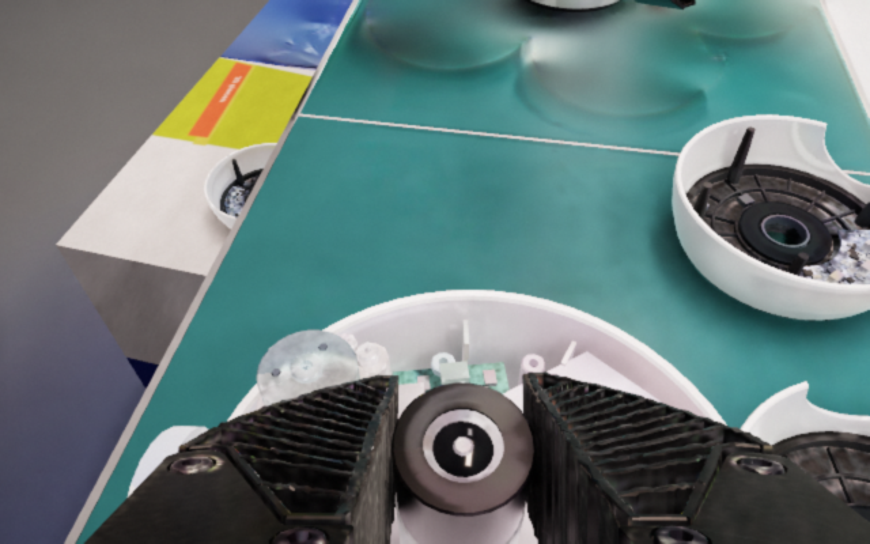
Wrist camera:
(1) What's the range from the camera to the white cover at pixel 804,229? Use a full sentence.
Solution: The distance between the lens and the white cover at pixel 804,229 is 33.3 cm.
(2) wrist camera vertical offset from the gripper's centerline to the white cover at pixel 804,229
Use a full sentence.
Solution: The up/down offset of the white cover at pixel 804,229 from the tool axis, in the tool frame, is 3.5 cm up.
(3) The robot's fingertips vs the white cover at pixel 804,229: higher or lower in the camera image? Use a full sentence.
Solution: The robot's fingertips are lower in the camera image.
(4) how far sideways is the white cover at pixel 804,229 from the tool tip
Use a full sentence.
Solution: The lateral shift required before the jaws line up with the white cover at pixel 804,229 is 17.9 cm to the right.
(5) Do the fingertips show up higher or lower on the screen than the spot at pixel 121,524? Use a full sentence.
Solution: The fingertips are higher in the shot.
